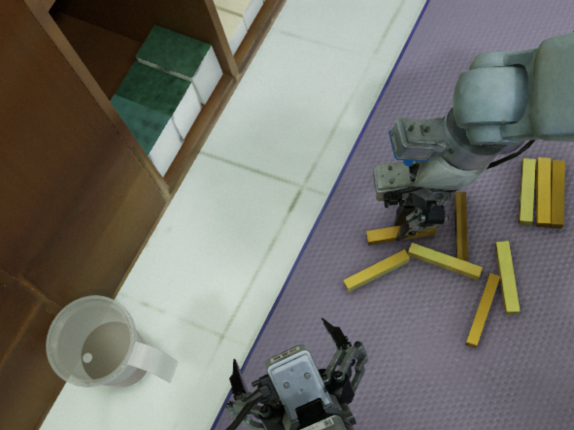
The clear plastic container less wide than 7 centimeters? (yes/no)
no
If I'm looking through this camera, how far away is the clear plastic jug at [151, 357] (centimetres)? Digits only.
94.5
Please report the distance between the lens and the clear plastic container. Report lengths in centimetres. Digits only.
96.9
